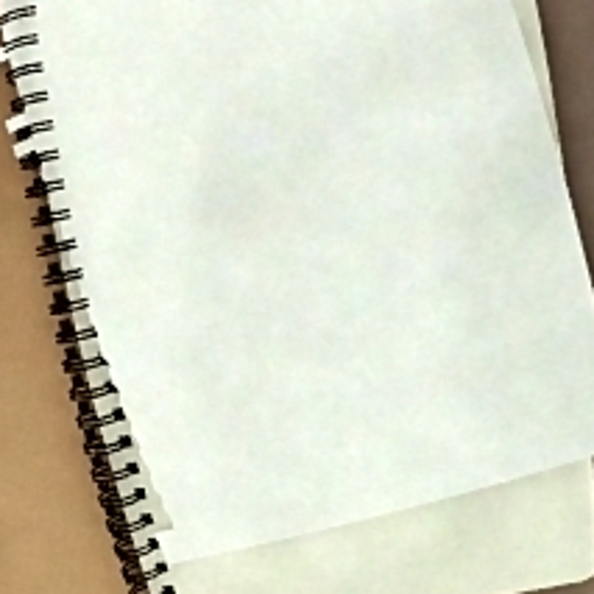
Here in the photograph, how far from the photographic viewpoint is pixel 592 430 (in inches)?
7.27

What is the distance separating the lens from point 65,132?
0.19 meters

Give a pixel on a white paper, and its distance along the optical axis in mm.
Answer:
[308, 221], 186 mm

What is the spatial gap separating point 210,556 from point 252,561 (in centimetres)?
1.3

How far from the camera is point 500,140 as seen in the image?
17.6 cm

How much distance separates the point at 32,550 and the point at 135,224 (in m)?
0.12

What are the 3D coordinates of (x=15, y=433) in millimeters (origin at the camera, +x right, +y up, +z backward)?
(-90, -42, -215)

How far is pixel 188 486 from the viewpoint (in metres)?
0.20

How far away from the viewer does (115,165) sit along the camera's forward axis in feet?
0.62

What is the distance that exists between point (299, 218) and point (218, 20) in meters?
0.06

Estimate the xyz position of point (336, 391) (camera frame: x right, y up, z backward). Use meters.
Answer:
(0.010, -0.025, -0.192)

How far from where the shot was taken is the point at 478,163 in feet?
0.58

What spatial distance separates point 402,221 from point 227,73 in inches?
2.34

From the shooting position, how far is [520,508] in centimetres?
19.3

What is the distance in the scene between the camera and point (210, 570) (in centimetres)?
20.9
